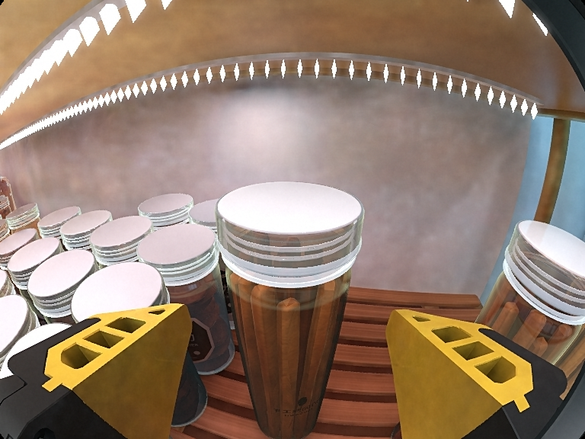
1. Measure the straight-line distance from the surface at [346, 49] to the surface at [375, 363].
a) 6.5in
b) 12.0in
b)
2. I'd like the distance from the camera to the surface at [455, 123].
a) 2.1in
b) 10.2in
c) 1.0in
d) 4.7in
b)
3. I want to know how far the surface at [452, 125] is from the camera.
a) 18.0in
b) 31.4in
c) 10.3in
c)
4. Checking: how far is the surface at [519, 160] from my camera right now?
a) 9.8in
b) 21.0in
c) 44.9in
a)
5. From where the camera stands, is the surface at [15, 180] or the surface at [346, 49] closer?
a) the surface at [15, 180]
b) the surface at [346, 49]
b)
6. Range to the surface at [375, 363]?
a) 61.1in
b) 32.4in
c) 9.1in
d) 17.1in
c)
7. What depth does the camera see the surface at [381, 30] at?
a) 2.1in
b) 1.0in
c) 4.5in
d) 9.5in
c)
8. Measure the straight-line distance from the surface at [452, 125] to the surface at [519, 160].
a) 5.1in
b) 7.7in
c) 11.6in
a)
